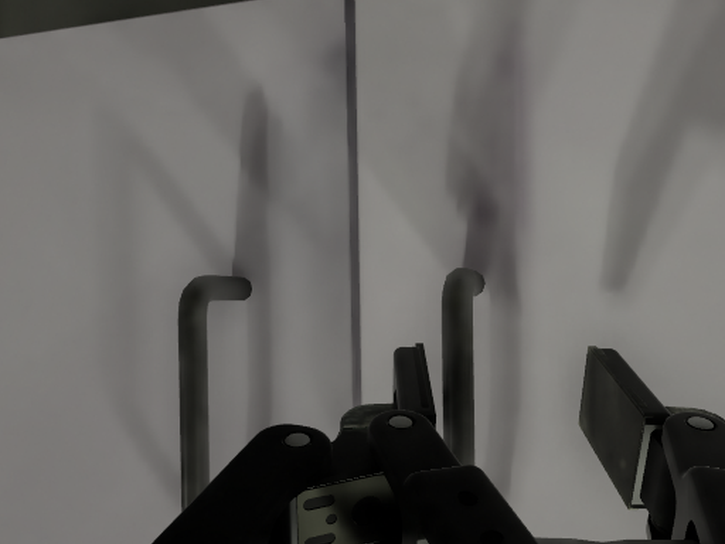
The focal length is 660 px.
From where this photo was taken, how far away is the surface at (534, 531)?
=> 0.187m
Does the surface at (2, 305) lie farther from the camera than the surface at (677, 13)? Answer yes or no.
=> yes
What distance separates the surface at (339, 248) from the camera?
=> 0.207m
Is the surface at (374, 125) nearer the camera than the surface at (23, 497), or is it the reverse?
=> the surface at (374, 125)
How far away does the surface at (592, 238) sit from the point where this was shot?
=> 0.186m
